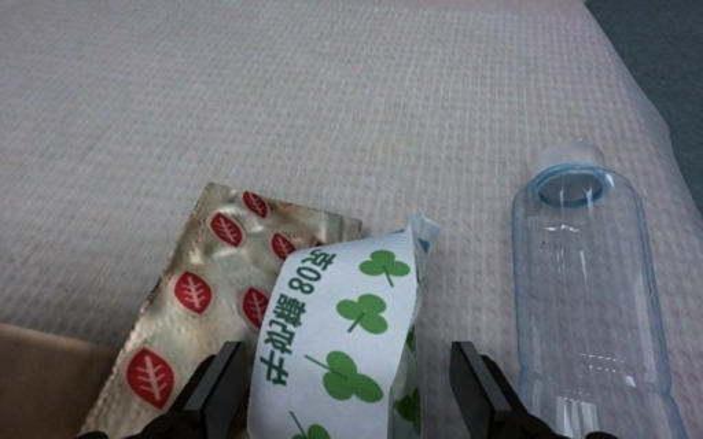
whether point (55, 70) is farther from the viewer than point (14, 169)
Answer yes or no.
Answer:
yes
Give me the range from the camera to point (330, 299).
Answer:
12.7 cm
Which is the more distant of point (485, 269) and point (390, 365)?
Answer:
point (485, 269)
Tell me the distance between point (485, 269) and point (404, 224).
Answer:
5.7 cm
how far is point (14, 169) from point (55, 70) in real life
Answer:
11.8 cm
Tell me how far into the scene point (404, 224) sits, measured from the camera.
Answer:
21.5 cm
